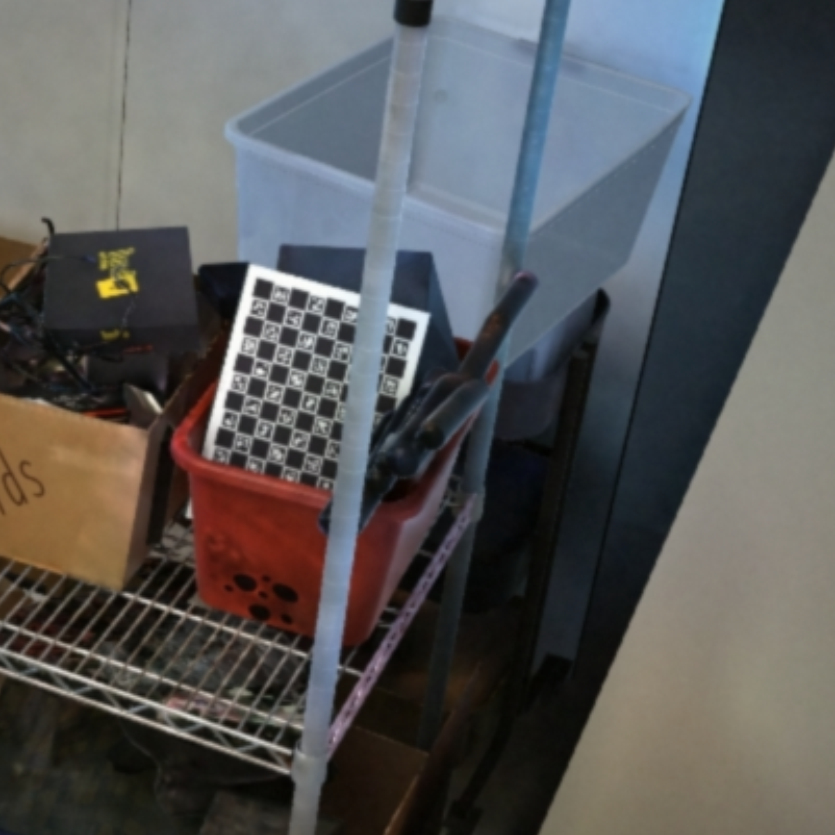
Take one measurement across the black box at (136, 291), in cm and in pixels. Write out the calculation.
Real size ≈ 15.7 cm
Edges: (44, 296), (193, 288)
Apparent size = sqrt((193 - 44)^2 + (296 - 288)^2) = 149 px
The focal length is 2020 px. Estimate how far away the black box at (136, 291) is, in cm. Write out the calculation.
Depth = focal length * real size / apparent size = 2020 * 15.7 / 149 = 212.8 cm
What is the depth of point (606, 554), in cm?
351.7
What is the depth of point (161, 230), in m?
2.292
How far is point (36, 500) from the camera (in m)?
2.121
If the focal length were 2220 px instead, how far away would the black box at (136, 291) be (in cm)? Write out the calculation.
Depth = focal length * real size / apparent size = 2220 * 15.7 / 149 = 233.9 cm
